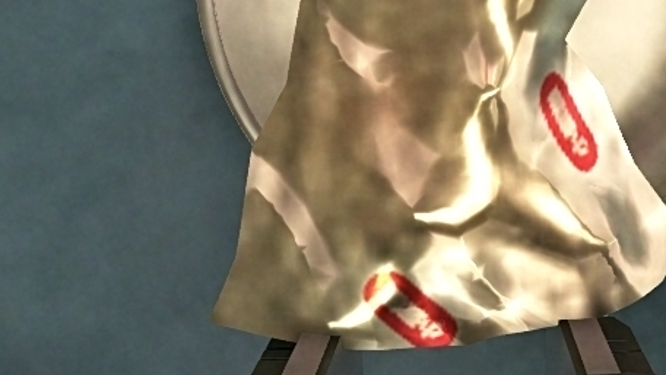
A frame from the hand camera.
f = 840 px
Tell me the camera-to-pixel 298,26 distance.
Pixel 298,26 has a depth from the camera of 14.9 cm.
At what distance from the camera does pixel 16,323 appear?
Measured from the camera, pixel 16,323 is 23.6 cm away.
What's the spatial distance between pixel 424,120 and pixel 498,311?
In the real scene, pixel 424,120 and pixel 498,311 are separated by 3.4 cm, point to point.
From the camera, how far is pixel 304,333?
The depth of pixel 304,333 is 14.0 cm.
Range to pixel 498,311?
The z-distance from the camera to pixel 498,311 is 13.7 cm.
